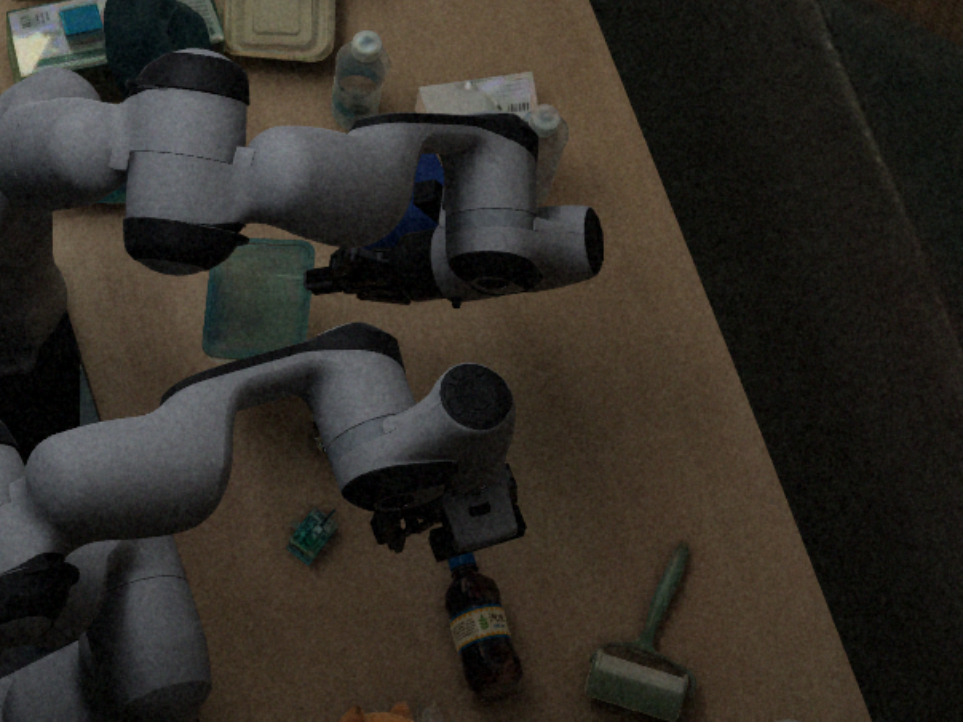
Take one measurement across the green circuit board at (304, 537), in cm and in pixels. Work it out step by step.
Physical span ≈ 5.5 cm
Endpoints: (292, 553), (323, 514)
Apparent span = sqrt((323 - 292)^2 + (553 - 514)^2) = 50 px
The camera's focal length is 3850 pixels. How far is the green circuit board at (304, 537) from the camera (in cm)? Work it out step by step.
Distance from the camera = focal length * physical span / apparent span = 3850 * 5.5 / 50 = 423.5 cm
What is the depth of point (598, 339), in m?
4.314
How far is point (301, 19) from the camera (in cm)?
441.7
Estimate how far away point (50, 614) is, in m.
3.442
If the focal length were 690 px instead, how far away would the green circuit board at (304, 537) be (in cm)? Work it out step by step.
Distance from the camera = focal length * physical span / apparent span = 690 * 5.5 / 50 = 75.9 cm
